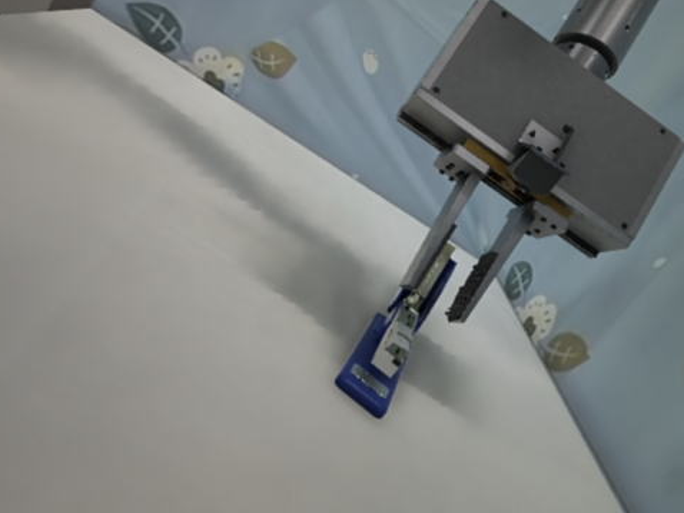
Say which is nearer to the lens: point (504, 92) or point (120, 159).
point (504, 92)
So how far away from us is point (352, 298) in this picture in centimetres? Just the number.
47.9
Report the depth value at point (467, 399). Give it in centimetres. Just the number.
45.7
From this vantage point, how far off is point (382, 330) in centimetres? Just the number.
41.7
